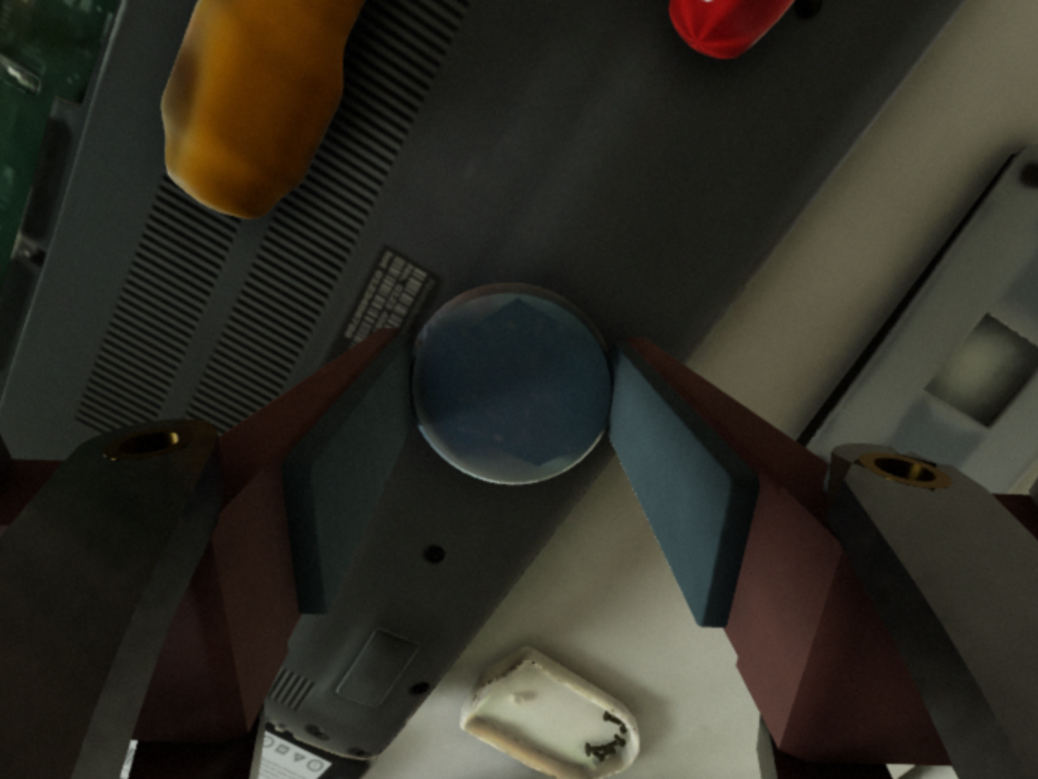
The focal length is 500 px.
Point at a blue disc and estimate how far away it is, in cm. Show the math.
Position in the image: (492, 414)
Opposite edges: (408, 383), (614, 383)
Size in the image = 614 - 408 = 206 px
True size ≈ 4.2 cm
Distance = focal length × true size / size in the image = 500 × 4.2 / 206 = 10.2 cm
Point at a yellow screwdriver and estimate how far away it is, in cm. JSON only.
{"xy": [237, 119], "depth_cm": 8.4}
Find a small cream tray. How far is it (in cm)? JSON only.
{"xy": [533, 706], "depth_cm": 19.3}
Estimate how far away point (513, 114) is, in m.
0.107
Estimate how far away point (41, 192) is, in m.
0.116
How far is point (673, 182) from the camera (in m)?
0.110
